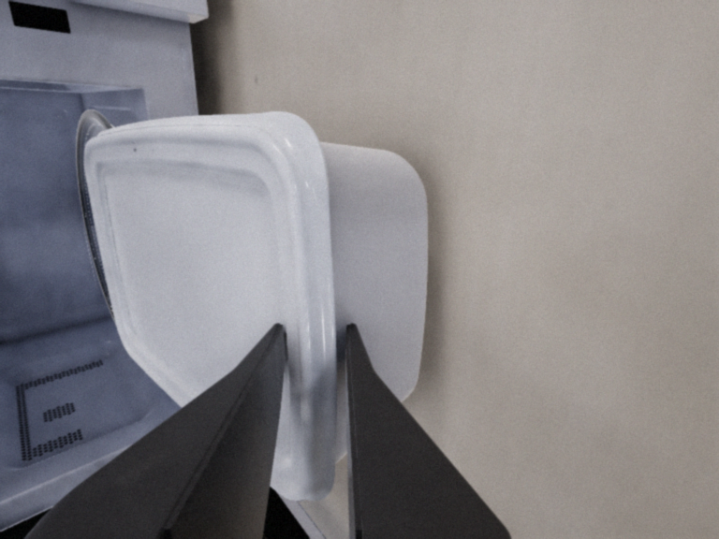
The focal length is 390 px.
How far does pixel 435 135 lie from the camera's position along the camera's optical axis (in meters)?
0.16

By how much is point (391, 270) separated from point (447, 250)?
40 mm

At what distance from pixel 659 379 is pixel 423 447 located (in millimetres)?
89

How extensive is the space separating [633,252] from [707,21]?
0.06 m

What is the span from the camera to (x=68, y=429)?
1.173ft

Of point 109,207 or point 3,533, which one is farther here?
point 3,533

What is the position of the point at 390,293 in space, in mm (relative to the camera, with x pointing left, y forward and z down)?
(-11, 137, 8)

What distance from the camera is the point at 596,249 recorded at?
0.12 meters

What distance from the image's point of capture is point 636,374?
0.12m

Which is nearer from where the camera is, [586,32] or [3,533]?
[586,32]

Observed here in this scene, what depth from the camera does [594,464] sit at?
135mm

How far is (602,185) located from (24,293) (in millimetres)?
581

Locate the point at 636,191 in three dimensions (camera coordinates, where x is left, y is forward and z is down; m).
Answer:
(-0.078, 0.110, -0.022)

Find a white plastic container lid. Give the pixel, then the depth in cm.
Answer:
[256,247], 12.2 cm

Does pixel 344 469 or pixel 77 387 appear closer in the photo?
pixel 344 469

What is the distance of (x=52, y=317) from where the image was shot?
0.48 meters

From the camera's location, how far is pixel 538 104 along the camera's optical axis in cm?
12.4

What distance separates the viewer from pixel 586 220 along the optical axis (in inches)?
4.76
